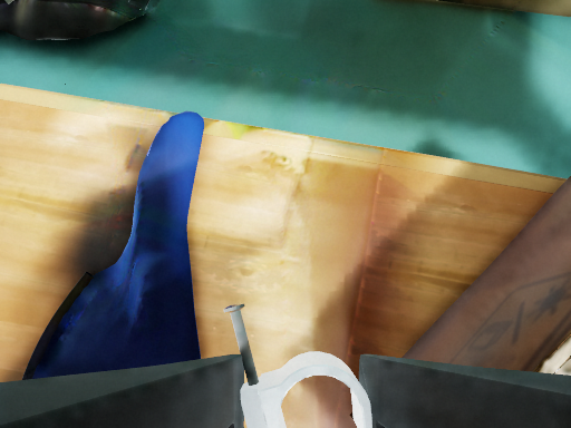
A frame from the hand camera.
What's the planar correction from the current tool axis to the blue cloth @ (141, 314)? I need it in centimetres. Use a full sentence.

It's 8.2 centimeters left and 2.9 centimeters down in the gripper's frame.

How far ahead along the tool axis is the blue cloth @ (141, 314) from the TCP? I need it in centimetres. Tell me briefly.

13.2 centimeters more.

